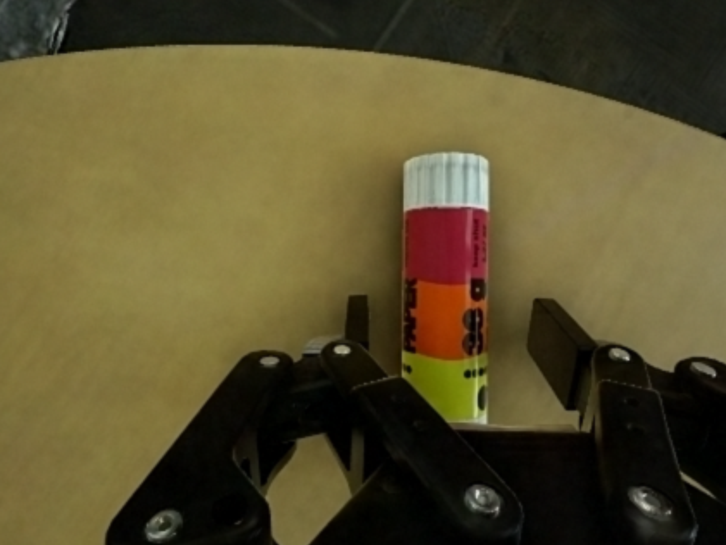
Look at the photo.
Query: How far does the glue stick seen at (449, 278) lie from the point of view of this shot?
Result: About 0.145 m
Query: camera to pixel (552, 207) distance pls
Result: About 0.175 m
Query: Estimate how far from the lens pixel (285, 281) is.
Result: About 0.173 m
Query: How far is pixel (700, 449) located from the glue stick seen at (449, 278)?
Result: About 0.079 m
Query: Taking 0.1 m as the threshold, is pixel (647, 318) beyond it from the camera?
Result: Yep
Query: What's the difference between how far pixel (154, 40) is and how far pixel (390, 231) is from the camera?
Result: About 0.728 m
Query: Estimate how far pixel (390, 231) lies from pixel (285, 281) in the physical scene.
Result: About 0.044 m
